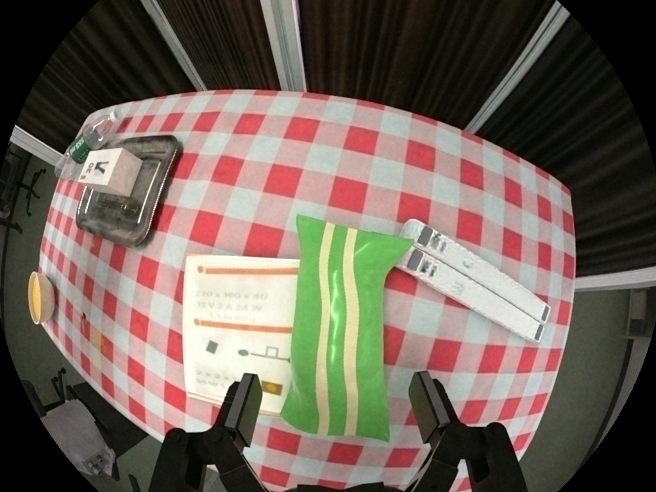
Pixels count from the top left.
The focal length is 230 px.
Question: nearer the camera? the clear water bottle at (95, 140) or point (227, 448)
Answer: point (227, 448)

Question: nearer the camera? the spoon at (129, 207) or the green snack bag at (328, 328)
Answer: the green snack bag

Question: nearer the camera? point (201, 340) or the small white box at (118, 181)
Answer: point (201, 340)

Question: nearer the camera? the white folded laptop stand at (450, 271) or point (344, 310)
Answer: point (344, 310)

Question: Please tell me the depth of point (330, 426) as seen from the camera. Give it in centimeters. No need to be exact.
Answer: 16 centimeters

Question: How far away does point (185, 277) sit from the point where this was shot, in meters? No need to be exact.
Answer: 0.21 meters

